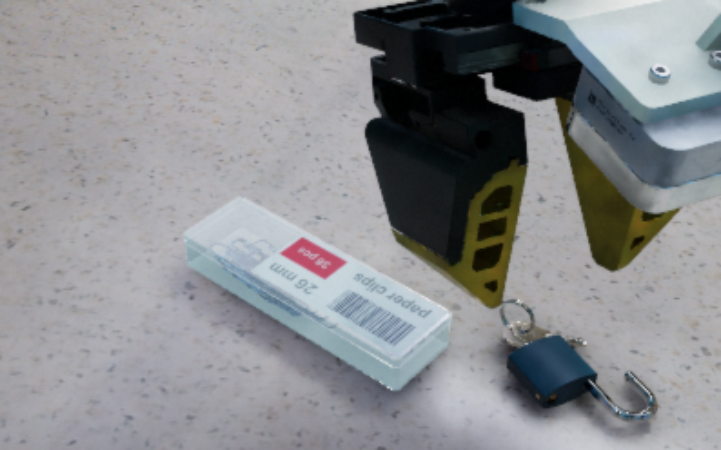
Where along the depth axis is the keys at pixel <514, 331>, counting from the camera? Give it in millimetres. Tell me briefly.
It's about 478 millimetres away.

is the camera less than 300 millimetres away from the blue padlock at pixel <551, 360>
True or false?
false

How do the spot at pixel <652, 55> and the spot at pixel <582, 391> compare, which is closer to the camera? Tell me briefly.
Should be the spot at pixel <652, 55>.

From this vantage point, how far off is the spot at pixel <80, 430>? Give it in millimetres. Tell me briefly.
449 millimetres or so.

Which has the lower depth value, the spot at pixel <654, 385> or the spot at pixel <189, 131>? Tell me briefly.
Closer: the spot at pixel <654, 385>

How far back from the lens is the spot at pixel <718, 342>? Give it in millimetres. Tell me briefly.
Close to 484 millimetres.

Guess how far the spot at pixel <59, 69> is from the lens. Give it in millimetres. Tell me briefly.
Depth: 643 millimetres.

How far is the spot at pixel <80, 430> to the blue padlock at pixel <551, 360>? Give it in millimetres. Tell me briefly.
Roughly 176 millimetres in a straight line.

